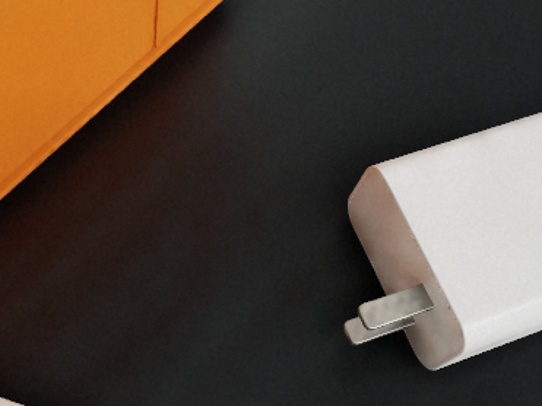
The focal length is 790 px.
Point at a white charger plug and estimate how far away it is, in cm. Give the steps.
Position in the image: (504, 262)
Edge pixels: (450, 141), (516, 338)
Size in pixels = sqrt((516 - 450)^2 + (338 - 141)^2) = 208 px
Actual size ≈ 4.5 cm
Depth = focal length * actual size / size in pixels = 790 * 4.5 / 208 = 17.1 cm
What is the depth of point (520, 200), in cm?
17.2
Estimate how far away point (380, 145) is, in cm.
20.9
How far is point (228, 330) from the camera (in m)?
0.185
